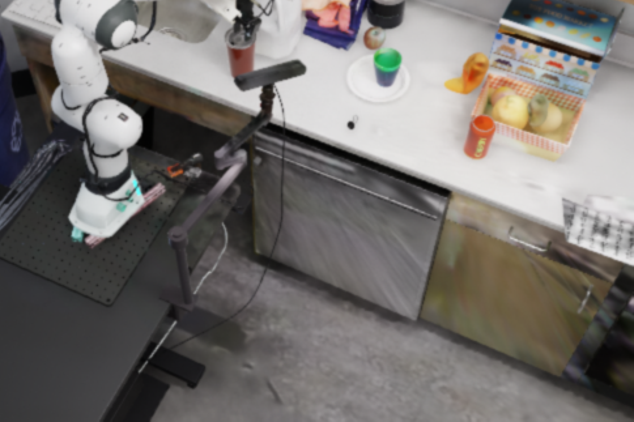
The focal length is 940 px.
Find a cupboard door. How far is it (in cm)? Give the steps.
Pixel: (481, 297)
Edge pixels: (431, 269), (586, 330)
Size in the image = sqrt((586 - 431)**2 + (330 - 269)**2) = 167 px
Physical size ~ 46.6 cm
Distance = focal length * physical size / size in the image = 940 * 46.6 / 167 = 262.3 cm
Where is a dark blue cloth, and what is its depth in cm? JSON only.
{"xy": [315, 30], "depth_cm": 281.7}
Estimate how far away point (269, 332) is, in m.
3.209
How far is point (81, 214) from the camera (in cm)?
253.7
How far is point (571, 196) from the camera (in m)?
2.434
